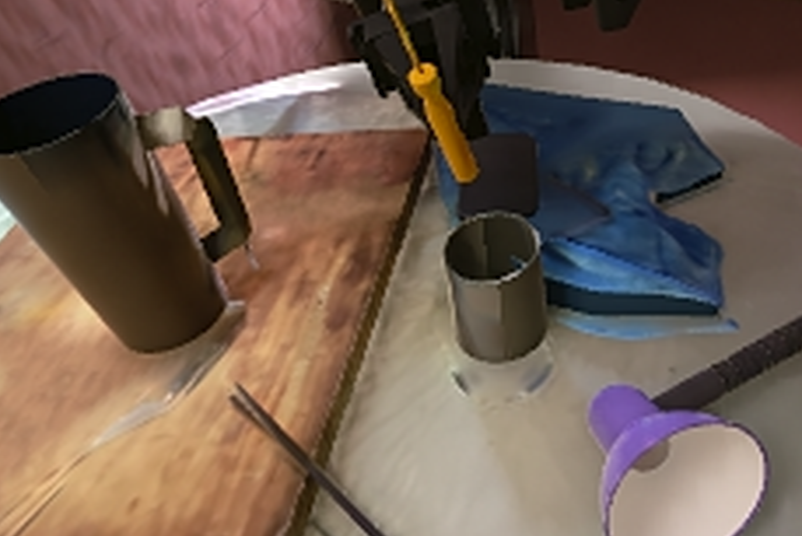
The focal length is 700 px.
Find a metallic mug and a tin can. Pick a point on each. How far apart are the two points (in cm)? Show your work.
Metallic mug: at (113, 229), depth ≈ 50.0 cm
Tin can: at (495, 303), depth ≈ 52.0 cm
Offset across the image ≈ 27.9 cm
Depth offset = 52.0 - 50.0 = 2.0 cm
Distance = √(offset across the image² + depth offset²) = √(27.9² + 2.0²) = 28.0 cm
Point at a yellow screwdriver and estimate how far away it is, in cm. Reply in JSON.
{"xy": [432, 85], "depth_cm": 44.2}
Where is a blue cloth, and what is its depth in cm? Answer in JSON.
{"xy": [618, 204], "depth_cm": 64.2}
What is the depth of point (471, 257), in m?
0.583
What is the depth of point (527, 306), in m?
0.536
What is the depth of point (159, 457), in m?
0.517
